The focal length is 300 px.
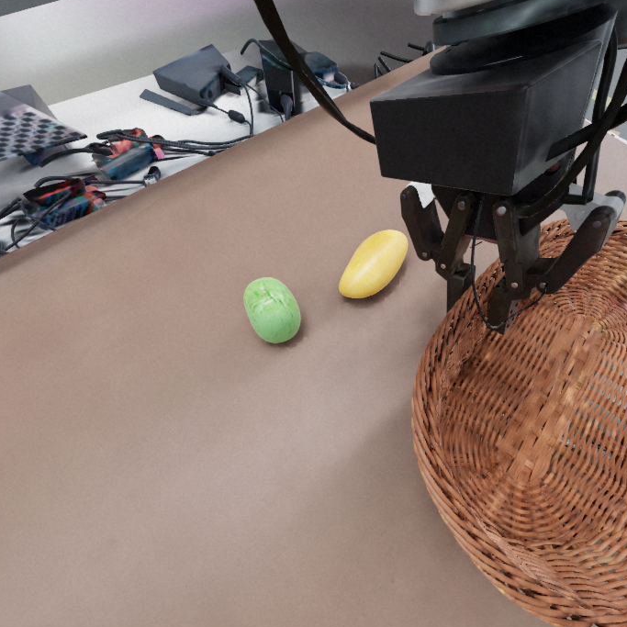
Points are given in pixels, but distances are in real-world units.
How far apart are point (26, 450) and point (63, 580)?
0.497ft

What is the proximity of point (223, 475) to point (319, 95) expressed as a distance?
351 mm

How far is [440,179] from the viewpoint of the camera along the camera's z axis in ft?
0.492

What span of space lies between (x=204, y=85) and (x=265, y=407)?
66.2cm

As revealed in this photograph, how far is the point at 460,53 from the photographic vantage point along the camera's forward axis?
161 millimetres

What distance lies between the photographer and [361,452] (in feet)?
1.051

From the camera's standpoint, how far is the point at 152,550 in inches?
11.43

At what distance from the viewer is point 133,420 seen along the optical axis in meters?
0.366

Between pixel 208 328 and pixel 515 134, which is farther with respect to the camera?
pixel 208 328

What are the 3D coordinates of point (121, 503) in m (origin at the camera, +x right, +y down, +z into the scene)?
(-0.205, 0.213, 0.318)

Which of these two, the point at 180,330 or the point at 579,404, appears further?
the point at 180,330

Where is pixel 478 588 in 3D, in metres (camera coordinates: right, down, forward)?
(0.168, 0.280, 0.239)

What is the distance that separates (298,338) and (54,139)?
0.485 meters

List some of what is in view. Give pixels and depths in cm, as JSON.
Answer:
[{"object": "yellow mango", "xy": [375, 260], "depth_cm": 39.5}, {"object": "green fruit", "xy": [273, 321], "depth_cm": 35.3}]

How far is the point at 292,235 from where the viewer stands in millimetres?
502

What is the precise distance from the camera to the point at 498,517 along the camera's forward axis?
199 mm

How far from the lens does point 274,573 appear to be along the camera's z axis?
267 mm

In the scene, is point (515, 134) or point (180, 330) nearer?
point (515, 134)
